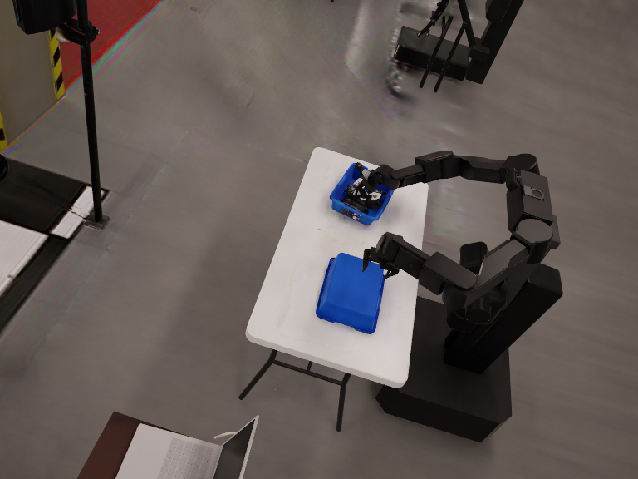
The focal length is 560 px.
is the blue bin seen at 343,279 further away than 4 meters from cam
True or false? False
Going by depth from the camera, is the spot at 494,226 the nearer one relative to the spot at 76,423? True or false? False
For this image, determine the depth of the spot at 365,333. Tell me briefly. It's about 2.09 meters away.
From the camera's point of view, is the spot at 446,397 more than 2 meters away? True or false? True
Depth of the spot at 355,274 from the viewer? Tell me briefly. Maybe 2.17 meters.
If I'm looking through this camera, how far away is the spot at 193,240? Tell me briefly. About 3.20 meters from the camera.
